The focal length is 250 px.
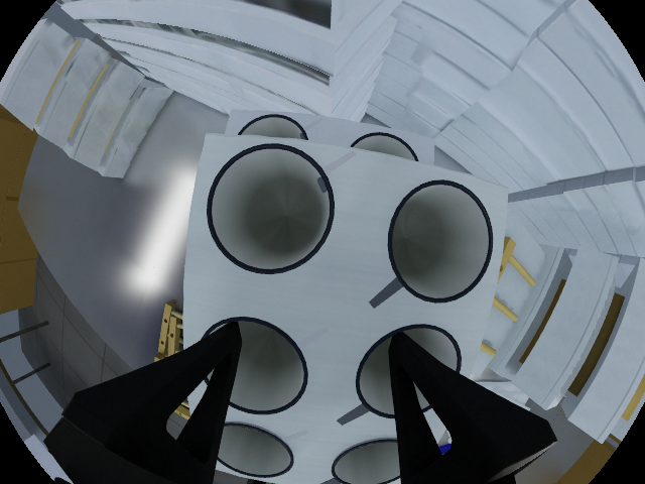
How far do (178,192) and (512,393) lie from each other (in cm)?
84.2

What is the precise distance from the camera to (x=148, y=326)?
0.409m

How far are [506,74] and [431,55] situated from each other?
3.11 inches

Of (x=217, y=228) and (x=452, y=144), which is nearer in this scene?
(x=217, y=228)

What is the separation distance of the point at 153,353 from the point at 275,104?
53.1cm

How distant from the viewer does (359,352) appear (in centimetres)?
9.9

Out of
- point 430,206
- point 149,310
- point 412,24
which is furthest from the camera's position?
point 149,310

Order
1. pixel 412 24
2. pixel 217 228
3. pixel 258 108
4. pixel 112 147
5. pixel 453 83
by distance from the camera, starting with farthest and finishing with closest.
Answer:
pixel 112 147 → pixel 258 108 → pixel 453 83 → pixel 412 24 → pixel 217 228

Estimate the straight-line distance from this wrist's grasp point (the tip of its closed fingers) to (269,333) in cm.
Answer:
5.9

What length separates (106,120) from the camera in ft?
0.900

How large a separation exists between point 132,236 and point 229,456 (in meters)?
0.462

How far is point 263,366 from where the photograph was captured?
13.7 centimetres

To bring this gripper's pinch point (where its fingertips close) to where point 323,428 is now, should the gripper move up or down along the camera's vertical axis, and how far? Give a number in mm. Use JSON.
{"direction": "down", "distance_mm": 52}

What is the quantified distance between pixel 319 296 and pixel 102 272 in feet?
1.935

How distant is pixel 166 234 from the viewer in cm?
39.9

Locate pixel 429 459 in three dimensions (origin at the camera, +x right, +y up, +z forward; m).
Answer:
(0.040, -0.081, 0.061)

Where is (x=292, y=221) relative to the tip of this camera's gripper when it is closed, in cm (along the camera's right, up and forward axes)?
(-1.5, 5.5, 4.4)

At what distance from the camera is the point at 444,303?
3.86 inches

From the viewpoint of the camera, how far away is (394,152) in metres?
0.168

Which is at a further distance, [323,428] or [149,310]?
[149,310]

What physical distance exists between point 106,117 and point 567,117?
2.102 feet

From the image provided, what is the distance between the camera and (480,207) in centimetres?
9.4

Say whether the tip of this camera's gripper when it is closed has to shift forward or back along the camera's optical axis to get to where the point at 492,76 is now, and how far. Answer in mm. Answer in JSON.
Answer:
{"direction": "forward", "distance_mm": 56}

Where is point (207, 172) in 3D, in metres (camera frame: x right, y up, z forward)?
(-0.049, 0.030, 0.095)

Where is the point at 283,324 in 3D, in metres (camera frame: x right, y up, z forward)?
(-0.016, -0.034, 0.098)

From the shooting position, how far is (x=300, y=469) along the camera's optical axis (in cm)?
10.2

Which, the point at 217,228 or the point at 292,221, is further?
the point at 292,221
